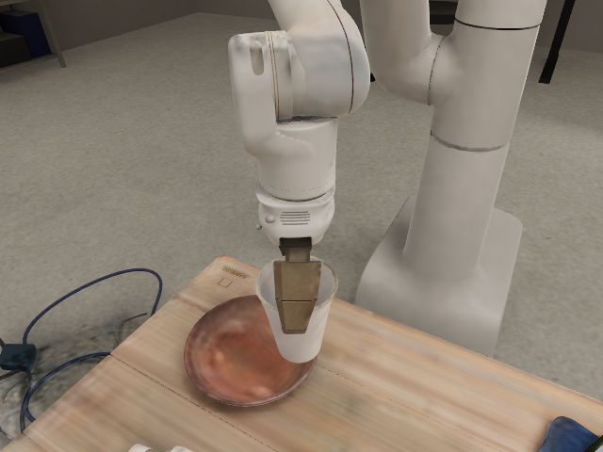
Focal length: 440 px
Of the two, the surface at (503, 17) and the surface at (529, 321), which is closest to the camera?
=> the surface at (503, 17)
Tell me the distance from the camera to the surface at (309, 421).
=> around 2.1 feet
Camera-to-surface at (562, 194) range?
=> around 6.2 feet
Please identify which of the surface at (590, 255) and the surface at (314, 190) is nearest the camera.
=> the surface at (314, 190)
